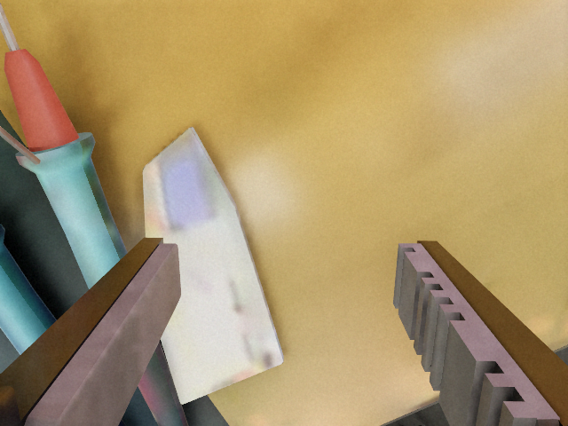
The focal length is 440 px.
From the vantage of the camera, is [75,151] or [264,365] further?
[264,365]

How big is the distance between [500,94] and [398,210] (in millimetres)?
38

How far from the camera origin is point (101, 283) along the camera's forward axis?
0.063 meters

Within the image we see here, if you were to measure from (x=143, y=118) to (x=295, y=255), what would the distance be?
0.053 m

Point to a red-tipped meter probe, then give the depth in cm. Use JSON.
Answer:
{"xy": [99, 243], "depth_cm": 10.6}

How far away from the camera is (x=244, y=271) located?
12.0cm

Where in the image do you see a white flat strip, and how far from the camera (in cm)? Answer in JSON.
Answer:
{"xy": [201, 217], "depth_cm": 11.4}

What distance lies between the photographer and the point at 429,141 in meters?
0.112

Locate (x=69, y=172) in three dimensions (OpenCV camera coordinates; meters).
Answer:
(-0.048, -0.009, 0.098)

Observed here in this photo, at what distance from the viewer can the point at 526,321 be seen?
0.425ft

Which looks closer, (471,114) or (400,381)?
(471,114)

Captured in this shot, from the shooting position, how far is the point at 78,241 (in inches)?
4.11

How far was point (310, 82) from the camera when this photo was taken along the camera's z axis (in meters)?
0.107

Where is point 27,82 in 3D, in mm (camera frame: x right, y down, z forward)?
(-53, -27, 91)

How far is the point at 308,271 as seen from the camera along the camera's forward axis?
4.86 inches

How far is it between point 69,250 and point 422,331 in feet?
0.327

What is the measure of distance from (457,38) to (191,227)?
0.080 meters

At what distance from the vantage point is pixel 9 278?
4.50 inches
